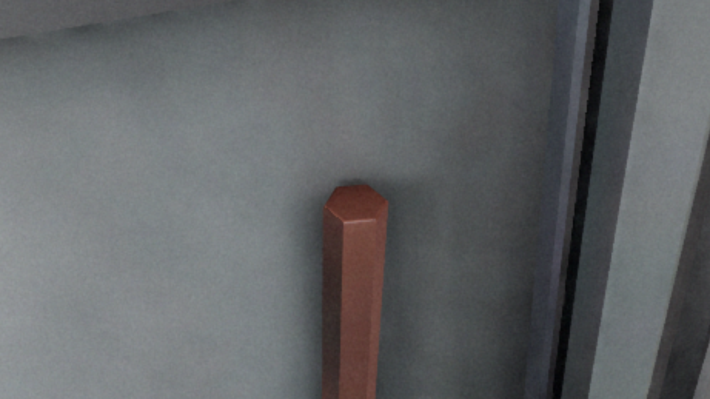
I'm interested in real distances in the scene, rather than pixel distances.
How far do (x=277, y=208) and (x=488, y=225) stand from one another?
0.082ft

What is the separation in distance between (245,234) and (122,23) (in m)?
0.029

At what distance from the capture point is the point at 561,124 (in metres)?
0.096

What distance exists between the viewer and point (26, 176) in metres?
0.096

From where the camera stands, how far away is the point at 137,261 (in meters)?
0.106

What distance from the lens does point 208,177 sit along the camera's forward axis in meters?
0.100

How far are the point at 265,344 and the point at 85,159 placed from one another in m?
0.036

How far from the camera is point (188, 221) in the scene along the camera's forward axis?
10.4 centimetres

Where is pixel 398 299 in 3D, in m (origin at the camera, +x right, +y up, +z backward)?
(0.005, -0.012, -0.117)

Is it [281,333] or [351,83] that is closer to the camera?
[351,83]

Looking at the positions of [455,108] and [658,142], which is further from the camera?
[455,108]

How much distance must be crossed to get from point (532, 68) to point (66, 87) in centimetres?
4.6

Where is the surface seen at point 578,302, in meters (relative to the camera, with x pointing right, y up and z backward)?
(0.023, -0.011, -0.100)

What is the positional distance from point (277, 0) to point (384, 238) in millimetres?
29

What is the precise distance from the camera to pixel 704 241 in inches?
3.81

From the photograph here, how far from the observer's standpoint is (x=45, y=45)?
8.7cm

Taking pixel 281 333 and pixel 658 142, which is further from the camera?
pixel 281 333

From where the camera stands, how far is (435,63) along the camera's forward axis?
9.5 centimetres

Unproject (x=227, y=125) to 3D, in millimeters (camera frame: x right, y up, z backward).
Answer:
(-13, 7, -96)

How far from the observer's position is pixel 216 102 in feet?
0.309
